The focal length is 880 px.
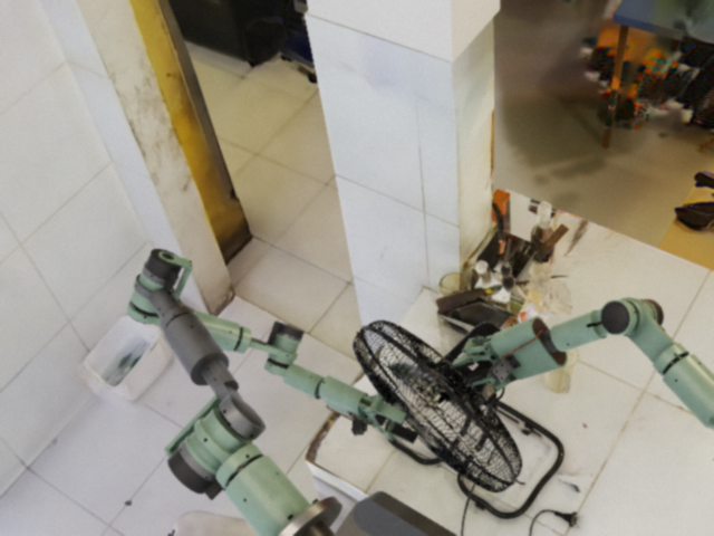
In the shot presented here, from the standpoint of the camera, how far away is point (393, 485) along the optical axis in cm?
190.5

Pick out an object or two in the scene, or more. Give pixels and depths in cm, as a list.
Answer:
- black fan (488, 395): 171.1 cm
- white plastic container (119, 351): 320.1 cm
- crumpled plastic bag (547, 294): 188.3 cm

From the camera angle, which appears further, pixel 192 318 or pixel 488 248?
pixel 488 248

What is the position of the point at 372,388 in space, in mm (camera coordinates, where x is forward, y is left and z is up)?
(2060, -35, -281)

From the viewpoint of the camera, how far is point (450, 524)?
1838mm

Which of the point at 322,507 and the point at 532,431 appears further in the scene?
the point at 532,431

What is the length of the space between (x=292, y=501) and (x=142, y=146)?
1.55m

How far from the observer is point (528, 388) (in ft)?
6.62

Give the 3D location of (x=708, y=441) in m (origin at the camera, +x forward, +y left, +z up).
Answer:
(1.889, -0.757, -0.373)

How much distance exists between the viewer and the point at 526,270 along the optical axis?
6.905ft

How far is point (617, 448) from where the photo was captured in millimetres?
1902

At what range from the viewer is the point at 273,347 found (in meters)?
1.81

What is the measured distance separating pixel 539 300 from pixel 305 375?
0.53 m

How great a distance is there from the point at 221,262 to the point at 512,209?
1277mm

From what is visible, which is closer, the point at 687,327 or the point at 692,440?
the point at 692,440

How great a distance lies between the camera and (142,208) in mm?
2925

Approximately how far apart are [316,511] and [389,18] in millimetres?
880

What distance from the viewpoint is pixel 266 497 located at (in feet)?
4.50
